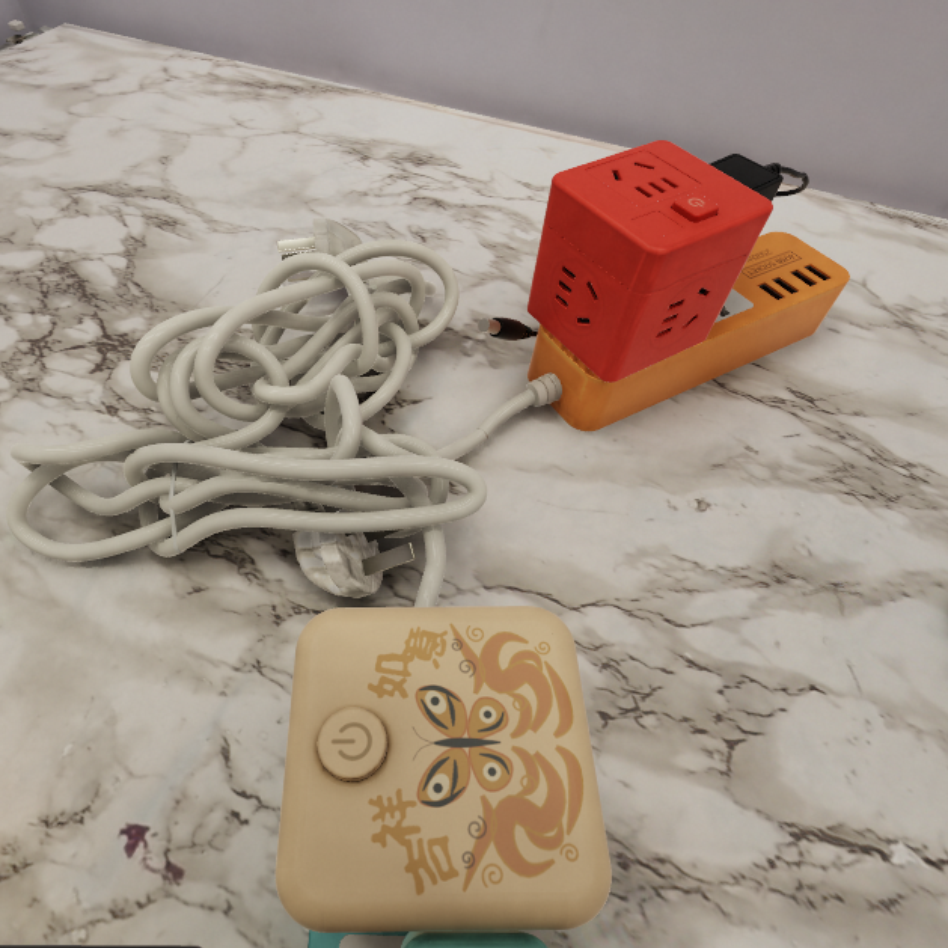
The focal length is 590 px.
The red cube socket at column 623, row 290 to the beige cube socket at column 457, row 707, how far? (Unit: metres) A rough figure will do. They're about 0.17m apart.
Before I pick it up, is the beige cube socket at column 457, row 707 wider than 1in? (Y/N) Y
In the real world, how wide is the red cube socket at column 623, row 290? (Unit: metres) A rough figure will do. I'd say 0.08m.
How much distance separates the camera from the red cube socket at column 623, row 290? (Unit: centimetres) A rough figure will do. 21cm.
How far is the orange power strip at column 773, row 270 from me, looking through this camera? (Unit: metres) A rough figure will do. Close to 0.29m.
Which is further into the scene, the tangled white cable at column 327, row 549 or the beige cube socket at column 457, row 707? The tangled white cable is deeper.
